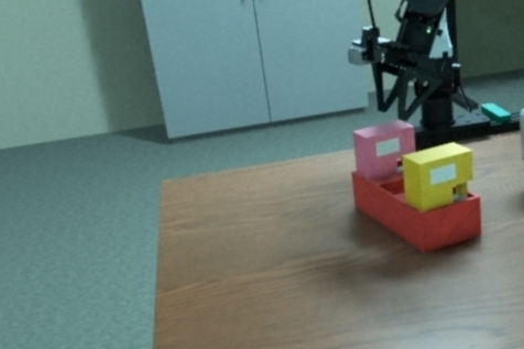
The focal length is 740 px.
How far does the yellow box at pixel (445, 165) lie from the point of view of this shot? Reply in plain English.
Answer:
It's about 1007 mm away.
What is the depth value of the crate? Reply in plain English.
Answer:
1091 mm, roughly.
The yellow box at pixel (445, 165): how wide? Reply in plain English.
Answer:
97 mm, roughly.
